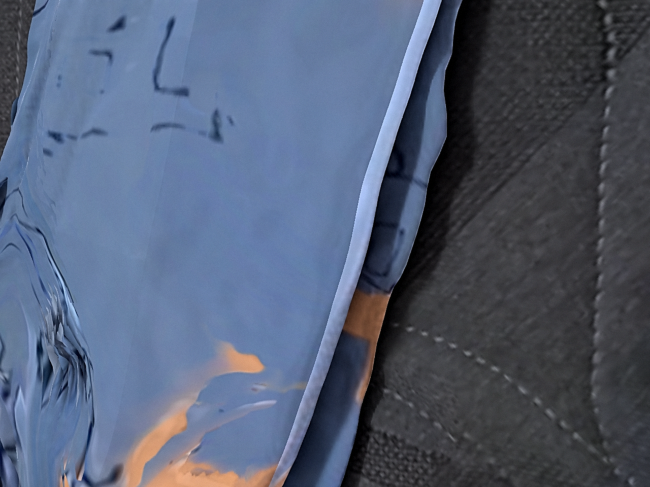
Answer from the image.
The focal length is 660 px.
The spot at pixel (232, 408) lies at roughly 19.2 centimetres from the camera.
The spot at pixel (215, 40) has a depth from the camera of 19.0 centimetres.
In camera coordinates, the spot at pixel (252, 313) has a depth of 19.0 centimetres.
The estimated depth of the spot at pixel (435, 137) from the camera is 18.5 centimetres.
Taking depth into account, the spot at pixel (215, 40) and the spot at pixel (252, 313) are 8.0 centimetres apart.
